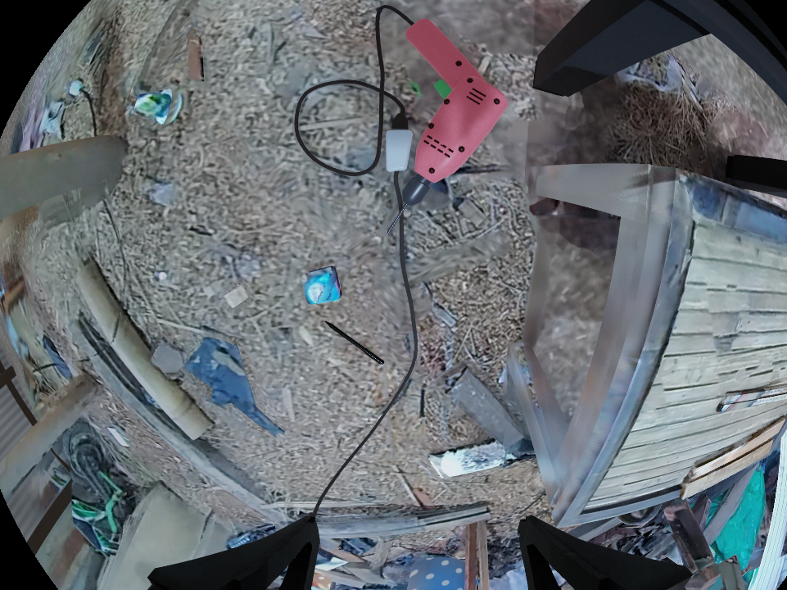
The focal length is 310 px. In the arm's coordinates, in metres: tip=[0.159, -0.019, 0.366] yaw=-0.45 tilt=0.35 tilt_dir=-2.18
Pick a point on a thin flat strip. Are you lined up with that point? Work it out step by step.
Thin flat strip: pixel (762, 394)
Going straight down, the gripper lands at: (432, 261)
Gap right in the picture ~ 0.368 m
Gap up in the picture ~ -0.021 m
Picture right, in the arm's axes = (cos(yaw), sin(yaw)) = (cos(-0.45), sin(-0.45)) = (0.900, -0.435)
Picture up, in the arm's axes = (-sin(yaw), cos(yaw)) = (0.435, 0.900)
Move = gap right * picture right + gap up * picture up = 0.368 * (0.900, -0.435) + (-0.021) * (0.435, 0.900) = (0.322, -0.179) m
Goal = tip + move = (0.159, -0.019) + (0.322, -0.179) = (0.481, -0.198) m
Length of the move = sqrt(0.322**2 + (-0.179)**2) = 0.368 m
Lined up (within 0.02 m)? 0.368 >= 0.02, so no
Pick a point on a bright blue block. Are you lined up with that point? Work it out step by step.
Bright blue block: pixel (327, 282)
Going straight down, the gripper lands at: (432, 261)
Gap right in the picture ~ -0.171 m
Gap up in the picture ~ -0.027 m
Picture right, in the arm's axes = (cos(yaw), sin(yaw)) = (cos(-0.45), sin(-0.45)) = (0.900, -0.435)
Picture up, in the arm's axes = (-sin(yaw), cos(yaw)) = (0.435, 0.900)
Move = gap right * picture right + gap up * picture up = -0.171 * (0.900, -0.435) + (-0.027) * (0.435, 0.900) = (-0.166, 0.050) m
Goal = tip + move = (0.159, -0.019) + (-0.166, 0.050) = (-0.007, 0.031) m
Length of the move = sqrt((-0.166)**2 + 0.050**2) = 0.173 m
Lined up (within 0.02 m)? 0.173 >= 0.02, so no
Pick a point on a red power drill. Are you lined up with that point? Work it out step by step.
Red power drill: pixel (465, 129)
Going straight down, the gripper lands at: (432, 261)
Gap right in the picture ~ 0.041 m
Gap up in the picture ~ 0.201 m
Picture right, in the arm's axes = (cos(yaw), sin(yaw)) = (cos(-0.45), sin(-0.45)) = (0.900, -0.435)
Picture up, in the arm's axes = (-sin(yaw), cos(yaw)) = (0.435, 0.900)
Move = gap right * picture right + gap up * picture up = 0.041 * (0.900, -0.435) + 0.201 * (0.435, 0.900) = (0.124, 0.163) m
Goal = tip + move = (0.159, -0.019) + (0.124, 0.163) = (0.283, 0.144) m
Length of the move = sqrt(0.124**2 + 0.163**2) = 0.205 m
Lined up (within 0.02 m)? 0.205 >= 0.02, so no
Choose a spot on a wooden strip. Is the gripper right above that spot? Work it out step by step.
Wooden strip: pixel (712, 478)
Going straight down, the gripper lands at: (432, 261)
Gap right in the picture ~ 0.360 m
Gap up in the picture ~ -0.145 m
Picture right, in the arm's axes = (cos(yaw), sin(yaw)) = (cos(-0.45), sin(-0.45)) = (0.900, -0.435)
Picture up, in the arm's axes = (-sin(yaw), cos(yaw)) = (0.435, 0.900)
Move = gap right * picture right + gap up * picture up = 0.360 * (0.900, -0.435) + (-0.145) * (0.435, 0.900) = (0.261, -0.287) m
Goal = tip + move = (0.159, -0.019) + (0.261, -0.287) = (0.420, -0.306) m
Length of the move = sqrt(0.261**2 + (-0.287)**2) = 0.388 m
Lined up (within 0.02 m)? 0.388 >= 0.02, so no
